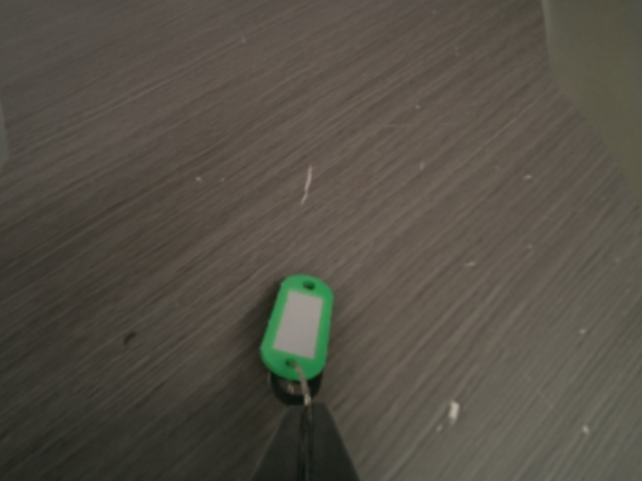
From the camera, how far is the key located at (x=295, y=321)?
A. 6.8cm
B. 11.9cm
B
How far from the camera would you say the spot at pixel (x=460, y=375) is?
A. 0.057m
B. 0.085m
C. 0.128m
C
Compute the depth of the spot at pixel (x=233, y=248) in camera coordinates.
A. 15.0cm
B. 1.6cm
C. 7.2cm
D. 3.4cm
A
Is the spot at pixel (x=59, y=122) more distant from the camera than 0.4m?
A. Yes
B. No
B
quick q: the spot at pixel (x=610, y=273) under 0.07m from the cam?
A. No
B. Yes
A
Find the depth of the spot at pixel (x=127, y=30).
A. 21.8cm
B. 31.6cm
A
